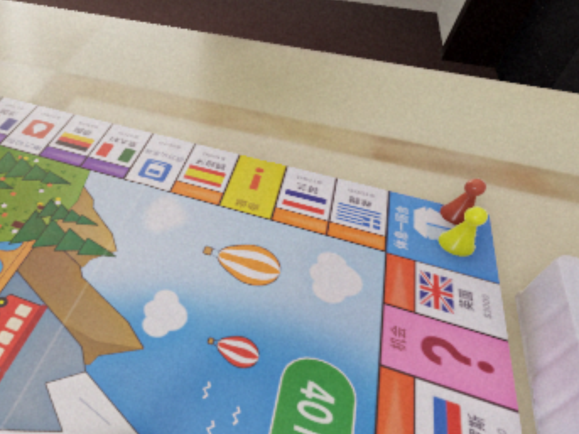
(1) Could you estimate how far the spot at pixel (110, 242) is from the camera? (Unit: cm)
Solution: I'd say 25.5 centimetres.
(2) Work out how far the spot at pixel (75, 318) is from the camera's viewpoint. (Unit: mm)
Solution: 215 millimetres or so.
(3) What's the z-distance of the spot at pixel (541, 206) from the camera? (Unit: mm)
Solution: Depth: 372 millimetres.
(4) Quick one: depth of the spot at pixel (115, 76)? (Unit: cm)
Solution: Roughly 38.4 centimetres from the viewpoint.
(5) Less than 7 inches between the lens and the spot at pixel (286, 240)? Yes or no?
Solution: No.
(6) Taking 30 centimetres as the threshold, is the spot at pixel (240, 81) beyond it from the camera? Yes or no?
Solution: Yes.
